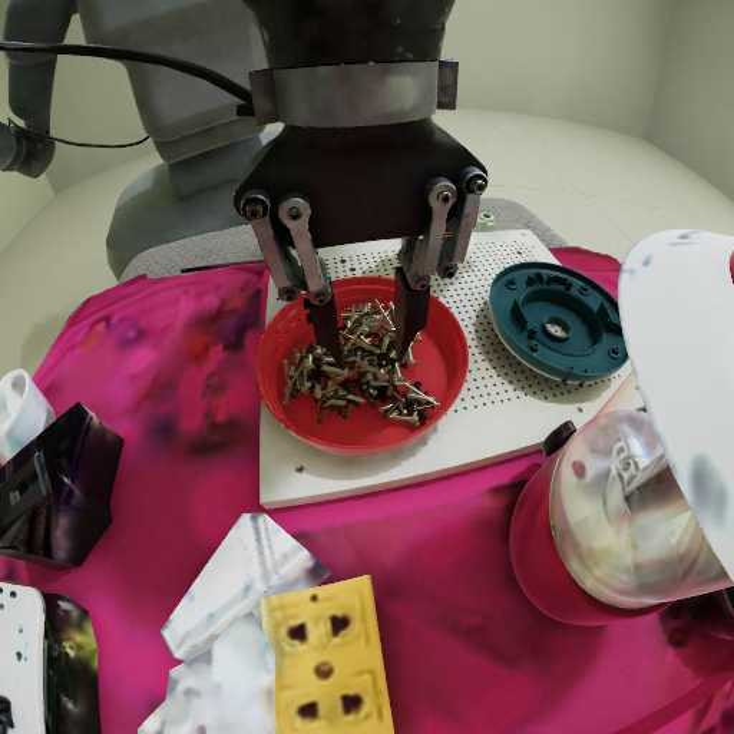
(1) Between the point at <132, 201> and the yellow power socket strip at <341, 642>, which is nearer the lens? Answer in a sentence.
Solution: Weighing the yellow power socket strip at <341, 642> against the point at <132, 201> for camera distance, the nearer is the yellow power socket strip at <341, 642>.
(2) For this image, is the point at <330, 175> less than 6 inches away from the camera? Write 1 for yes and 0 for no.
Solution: 1
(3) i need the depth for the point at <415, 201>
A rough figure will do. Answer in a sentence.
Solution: In this image, the depth of the point at <415, 201> is roughly 5 inches.
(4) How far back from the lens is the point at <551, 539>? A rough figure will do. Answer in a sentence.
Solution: In camera coordinates, the point at <551, 539> has a depth of 5 inches.
